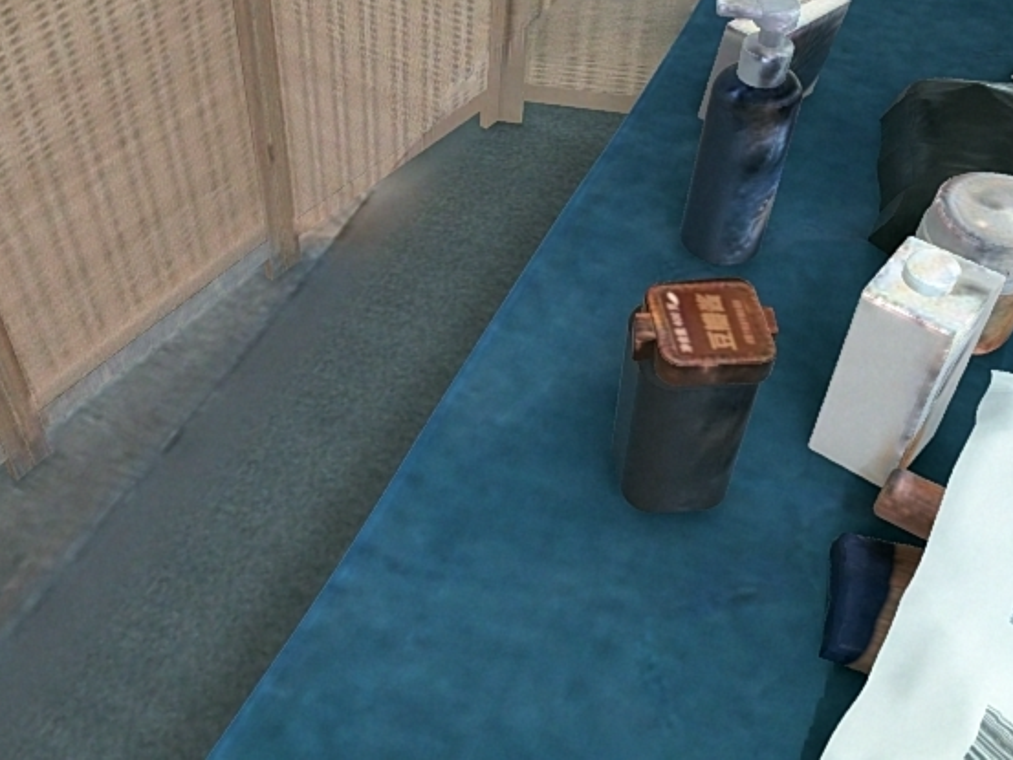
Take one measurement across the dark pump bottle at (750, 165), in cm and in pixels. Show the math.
Physical span ≈ 4.9 cm
Opposite edges: (698, 153), (780, 173)
Apparent span = √((780 - 698)² + (173 - 153)²) = 84 px
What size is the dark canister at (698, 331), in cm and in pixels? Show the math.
Physical span ≈ 6.7 cm
Opposite edges: (631, 331), (778, 331)
Apparent span = 778 - 631 = 147 px
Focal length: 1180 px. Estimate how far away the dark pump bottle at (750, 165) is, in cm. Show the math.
Distance from the camera = focal length × physical span / apparent span = 1180 × 4.9 / 84 = 68.8 cm
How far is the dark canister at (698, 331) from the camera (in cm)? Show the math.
Distance from the camera = focal length × physical span / apparent span = 1180 × 6.7 / 147 = 53.8 cm
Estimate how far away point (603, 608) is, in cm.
57.9
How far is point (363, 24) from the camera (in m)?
1.669
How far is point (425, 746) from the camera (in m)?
0.533
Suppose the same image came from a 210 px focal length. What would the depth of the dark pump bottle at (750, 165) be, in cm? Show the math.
Distance from the camera = focal length × physical span / apparent span = 210 × 4.9 / 84 = 12.2 cm
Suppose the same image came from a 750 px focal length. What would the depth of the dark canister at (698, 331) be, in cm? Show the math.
Distance from the camera = focal length × physical span / apparent span = 750 × 6.7 / 147 = 34.2 cm
